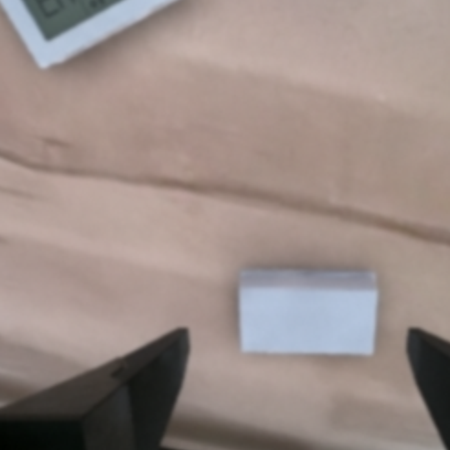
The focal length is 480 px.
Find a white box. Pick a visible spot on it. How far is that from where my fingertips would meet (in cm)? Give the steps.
Where the fingertips would meet: pixel (298, 334), depth ≈ 16.9 cm
White box: pixel (275, 306), depth ≈ 19.3 cm
Forward = object depth − fingertip depth = 19.3 − 16.9 = 2.4 cm
Right of the fingertips ≈ -0.8 cm
Down from the fingertips ≈ -0.4 cm
Straight-line distance = √(forward² + right² + down²) = √(2.4² + (-0.8)² + (-0.4)²) = 2.6 cm
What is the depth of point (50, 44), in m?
0.164
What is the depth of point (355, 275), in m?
0.201
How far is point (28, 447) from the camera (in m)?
0.096
